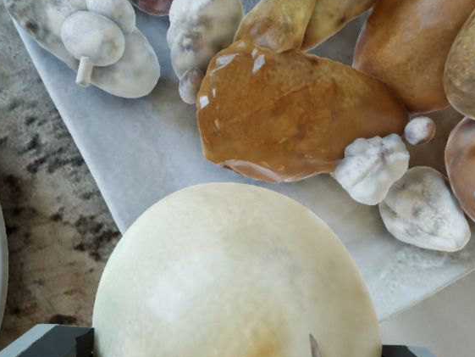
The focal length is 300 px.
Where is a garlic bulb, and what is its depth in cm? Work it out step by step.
Pixel: (361, 175)
Edge pixels: (348, 193), (396, 134)
Size in pixels = √((396 − 348)² + (193 − 134)²) = 76 px
True size ≈ 3.9 cm
Distance from the camera = focal length × true size ÷ size in pixels = 300 × 3.9 ÷ 76 = 15.4 cm
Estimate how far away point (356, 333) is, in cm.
6.4
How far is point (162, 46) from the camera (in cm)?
19.3
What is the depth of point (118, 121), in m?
0.18
